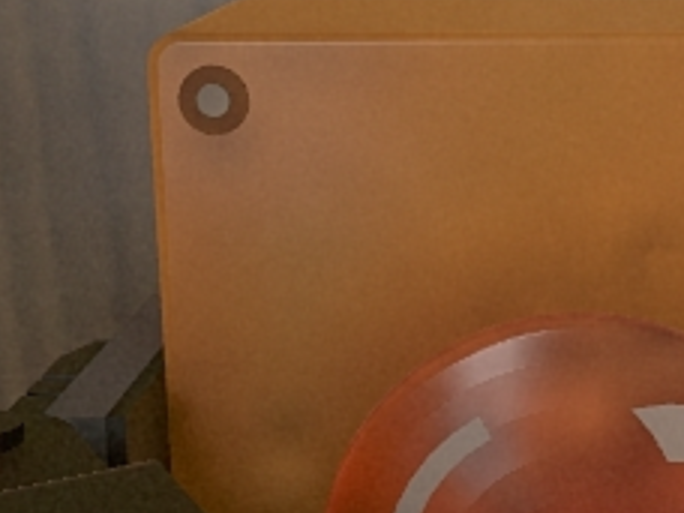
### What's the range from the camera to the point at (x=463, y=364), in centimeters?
Approx. 12 centimeters.

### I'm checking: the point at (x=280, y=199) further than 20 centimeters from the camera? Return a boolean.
False

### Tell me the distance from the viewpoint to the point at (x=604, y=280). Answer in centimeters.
Approx. 13 centimeters.

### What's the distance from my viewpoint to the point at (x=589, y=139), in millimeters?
Approx. 127 millimeters.

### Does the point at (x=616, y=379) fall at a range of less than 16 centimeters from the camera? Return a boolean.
True

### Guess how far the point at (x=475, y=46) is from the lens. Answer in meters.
Approx. 0.13 meters.

